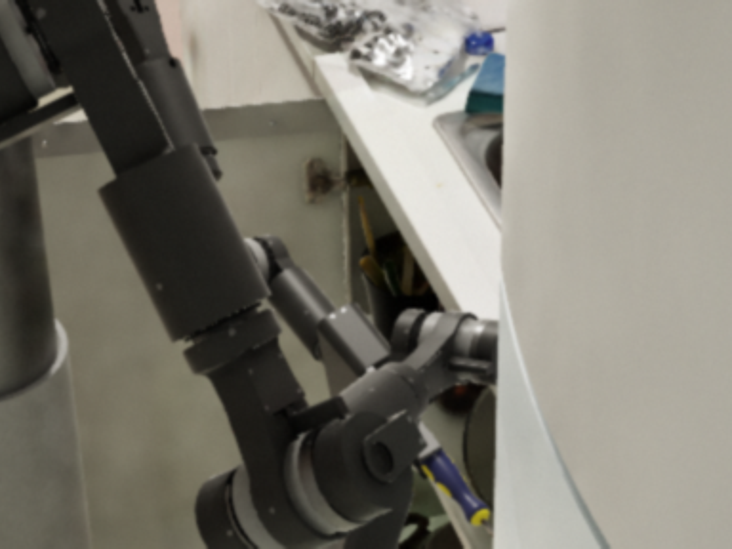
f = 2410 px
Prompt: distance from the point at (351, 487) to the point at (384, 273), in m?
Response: 1.03

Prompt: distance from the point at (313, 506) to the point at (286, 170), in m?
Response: 1.05

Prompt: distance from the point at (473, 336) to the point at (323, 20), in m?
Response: 0.77

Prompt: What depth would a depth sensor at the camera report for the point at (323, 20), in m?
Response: 2.72

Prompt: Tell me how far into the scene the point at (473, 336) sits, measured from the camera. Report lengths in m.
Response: 2.04

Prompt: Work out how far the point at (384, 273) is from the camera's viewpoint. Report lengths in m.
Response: 2.71

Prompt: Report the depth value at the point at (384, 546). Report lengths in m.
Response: 1.97

